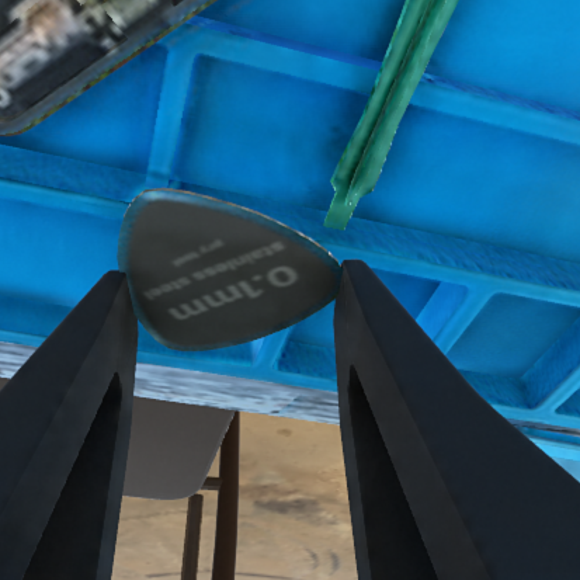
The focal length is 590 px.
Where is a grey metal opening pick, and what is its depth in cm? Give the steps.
Location: (274, 281)
Edges: (116, 255), (328, 304)
Apparent size = √((328 − 116)² + (304 − 255)²) = 218 px
Physical size ≈ 3.3 cm
Distance = focal length × physical size / apparent size = 590 × 3.3 / 218 = 8.9 cm
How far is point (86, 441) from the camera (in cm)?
8.1
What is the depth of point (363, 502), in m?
0.07
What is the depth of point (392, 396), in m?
0.06
